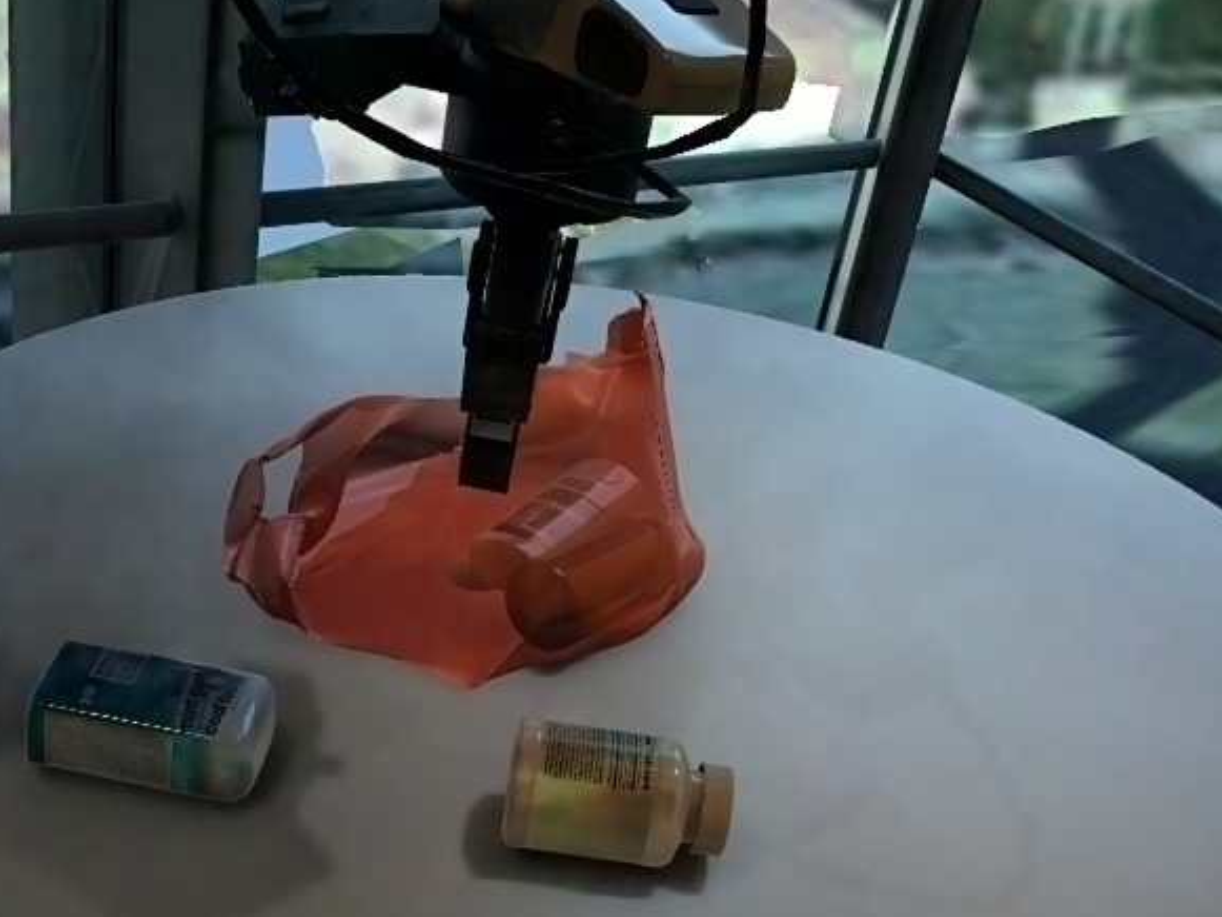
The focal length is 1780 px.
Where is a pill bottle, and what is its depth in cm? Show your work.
Pixel: (568, 802)
Endpoints: (509, 780), (702, 807)
Span in the image = sqrt((702 - 509)^2 + (807 - 780)^2) = 195 px
True span: about 8.3 cm
Distance = focal length * true span / span in the image = 1780 * 8.3 / 195 = 75.8 cm
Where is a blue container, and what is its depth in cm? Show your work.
Pixel: (116, 718)
Endpoints: (29, 696), (271, 744)
Span in the image = sqrt((271 - 29)^2 + (744 - 696)^2) = 247 px
True span: about 10.1 cm
Distance = focal length * true span / span in the image = 1780 * 10.1 / 247 = 72.8 cm
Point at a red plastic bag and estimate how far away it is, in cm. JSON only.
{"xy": [493, 564], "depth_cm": 84.8}
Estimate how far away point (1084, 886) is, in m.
0.818
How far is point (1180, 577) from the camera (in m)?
1.086
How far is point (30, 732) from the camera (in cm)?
74.1
